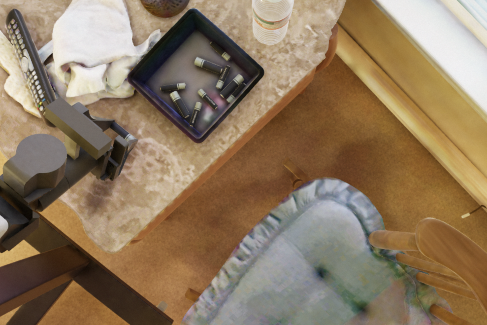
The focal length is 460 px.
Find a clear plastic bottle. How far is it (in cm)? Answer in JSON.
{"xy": [275, 29], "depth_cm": 73.8}
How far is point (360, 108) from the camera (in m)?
1.42
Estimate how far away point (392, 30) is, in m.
1.07
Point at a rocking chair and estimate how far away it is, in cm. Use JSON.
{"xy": [486, 283], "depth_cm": 70.9}
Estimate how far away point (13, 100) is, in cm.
81.4
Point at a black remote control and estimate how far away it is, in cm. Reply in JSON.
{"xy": [26, 50], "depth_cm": 77.6}
